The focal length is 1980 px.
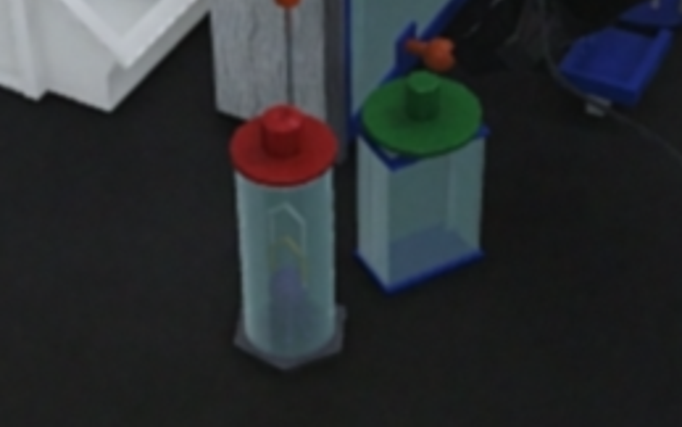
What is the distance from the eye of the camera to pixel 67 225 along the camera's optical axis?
4.076 feet

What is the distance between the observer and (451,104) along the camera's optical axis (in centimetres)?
114.3

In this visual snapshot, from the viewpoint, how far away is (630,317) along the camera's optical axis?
3.863 feet

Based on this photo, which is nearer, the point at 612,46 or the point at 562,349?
the point at 562,349

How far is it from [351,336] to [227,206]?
138 mm

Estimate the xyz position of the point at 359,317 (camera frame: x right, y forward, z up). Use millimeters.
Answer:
(11, 1180, -62)

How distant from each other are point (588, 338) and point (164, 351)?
247 millimetres

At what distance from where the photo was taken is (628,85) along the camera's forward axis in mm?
1287

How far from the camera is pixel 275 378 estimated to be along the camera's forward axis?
114.4 centimetres

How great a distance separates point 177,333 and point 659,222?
1.003 ft

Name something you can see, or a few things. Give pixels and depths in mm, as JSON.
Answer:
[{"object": "green lid", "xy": [422, 117], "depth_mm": 1129}, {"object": "cylinder", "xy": [283, 267], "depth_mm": 1097}, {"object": "rectangular jar", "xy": [422, 217], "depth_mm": 1166}, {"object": "red lid", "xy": [288, 138], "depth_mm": 1055}]

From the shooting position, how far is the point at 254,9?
123.7 centimetres

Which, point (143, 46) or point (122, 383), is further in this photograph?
point (143, 46)

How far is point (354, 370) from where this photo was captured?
1148 mm

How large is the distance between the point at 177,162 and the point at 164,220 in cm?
5.6

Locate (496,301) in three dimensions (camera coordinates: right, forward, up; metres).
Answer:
(0.092, 1.188, -0.053)

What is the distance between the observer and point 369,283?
1201 mm
